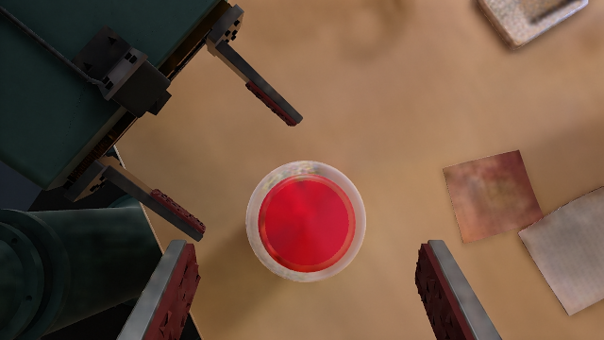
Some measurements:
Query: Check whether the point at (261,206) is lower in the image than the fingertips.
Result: No.
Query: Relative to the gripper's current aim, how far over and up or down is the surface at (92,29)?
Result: Move 11.1 centimeters left and 6.2 centimeters up to align with the surface at (92,29).
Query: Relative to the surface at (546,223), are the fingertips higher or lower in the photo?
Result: The fingertips are lower in the photo.
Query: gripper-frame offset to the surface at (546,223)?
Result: Measured from the fingertips in the tool frame, the surface at (546,223) lies 21.6 centimeters right, 10.7 centimeters down and 17.3 centimeters forward.
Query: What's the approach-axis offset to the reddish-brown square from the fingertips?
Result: The reddish-brown square is 19.7 centimeters ahead.
